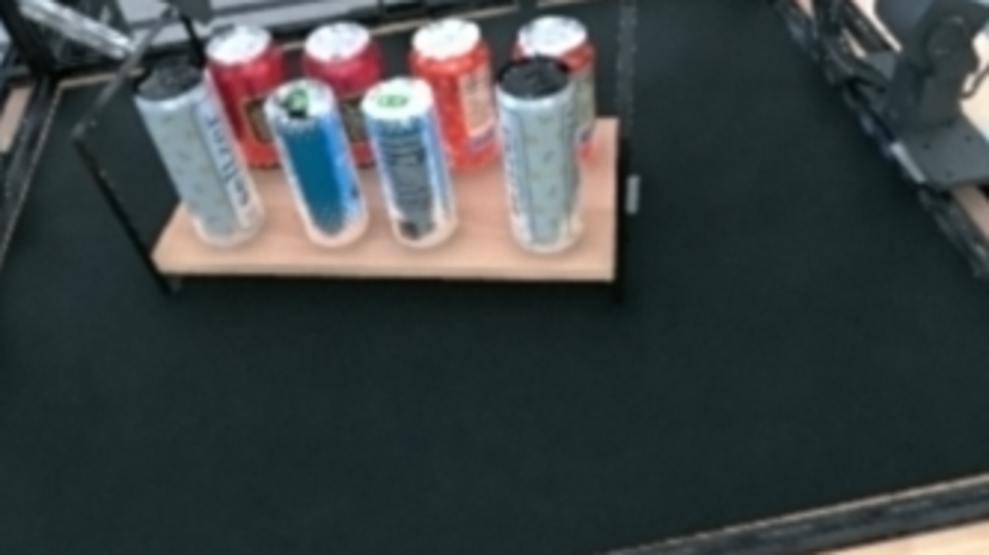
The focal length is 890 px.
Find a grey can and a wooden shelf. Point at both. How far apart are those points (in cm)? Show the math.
Grey can: pixel (230, 218), depth ≈ 73.9 cm
Wooden shelf: pixel (470, 188), depth ≈ 78.8 cm
Gap across the image ≈ 19.9 cm
Depth gap = 78.8 − 73.9 = 4.9 cm
Total distance = √(gap across the image² + depth gap²) = √(19.9² + 4.9²) = 20.5 cm
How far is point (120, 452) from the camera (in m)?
0.673
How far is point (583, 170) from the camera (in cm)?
79.2
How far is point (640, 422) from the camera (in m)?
0.650
